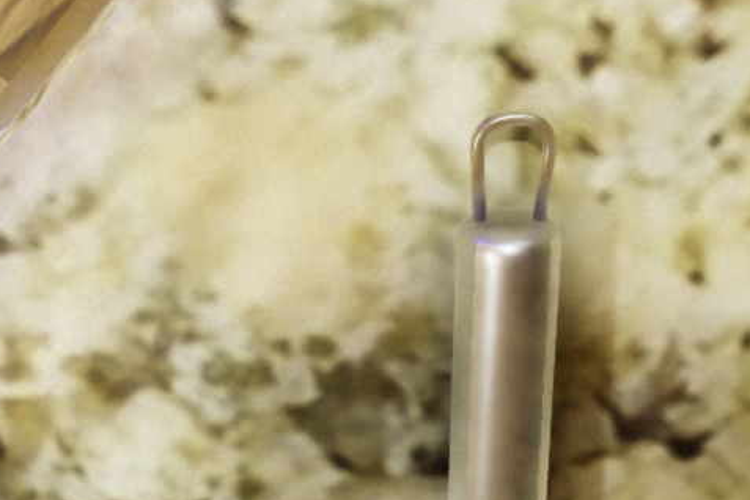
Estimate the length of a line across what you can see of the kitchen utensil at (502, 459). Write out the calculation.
Physical size ≈ 1.8 cm
Opposite edges: (449, 457), (548, 461)
Apparent size = sqrt((548 - 449)^2 + (461 - 457)^2) = 99 px
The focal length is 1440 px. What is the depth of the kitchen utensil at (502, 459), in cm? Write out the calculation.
Distance = focal length * physical size / apparent size = 1440 * 1.8 / 99 = 26.2 cm
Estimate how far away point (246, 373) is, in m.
0.273
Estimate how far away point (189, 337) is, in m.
0.270
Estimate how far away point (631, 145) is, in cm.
25.2
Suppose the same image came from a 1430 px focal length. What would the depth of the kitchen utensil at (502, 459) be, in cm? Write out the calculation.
Distance = focal length * physical size / apparent size = 1430 * 1.8 / 99 = 26.0 cm
